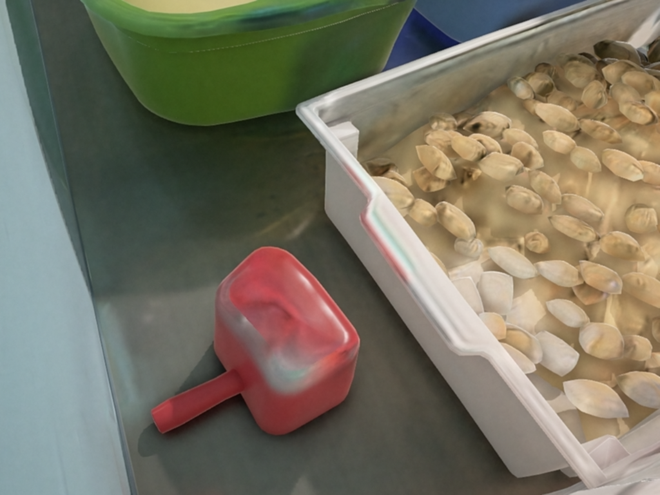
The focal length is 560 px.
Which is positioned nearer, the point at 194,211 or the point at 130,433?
the point at 130,433

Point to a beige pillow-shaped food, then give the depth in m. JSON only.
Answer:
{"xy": [439, 169], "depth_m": 0.422}

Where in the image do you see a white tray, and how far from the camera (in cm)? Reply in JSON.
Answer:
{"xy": [526, 419], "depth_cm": 31.0}

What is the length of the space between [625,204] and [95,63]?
0.478m

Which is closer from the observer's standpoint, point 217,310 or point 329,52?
point 217,310

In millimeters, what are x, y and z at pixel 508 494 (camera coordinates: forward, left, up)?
(355, -114, -158)

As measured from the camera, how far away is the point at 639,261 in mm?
415

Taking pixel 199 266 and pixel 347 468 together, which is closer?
pixel 347 468

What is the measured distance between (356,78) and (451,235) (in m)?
0.173

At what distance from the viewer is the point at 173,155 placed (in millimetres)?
474

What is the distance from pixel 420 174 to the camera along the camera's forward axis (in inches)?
17.26

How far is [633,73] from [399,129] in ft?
0.647

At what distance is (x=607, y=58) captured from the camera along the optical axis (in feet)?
1.706

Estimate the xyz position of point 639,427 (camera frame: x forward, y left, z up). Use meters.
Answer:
(0.367, -0.203, -0.119)

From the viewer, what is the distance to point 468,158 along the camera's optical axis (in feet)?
1.403

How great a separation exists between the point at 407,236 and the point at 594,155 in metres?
0.198

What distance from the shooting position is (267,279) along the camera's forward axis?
1.065 feet

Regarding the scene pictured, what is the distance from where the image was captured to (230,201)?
1.491ft

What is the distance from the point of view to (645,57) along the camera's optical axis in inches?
21.95
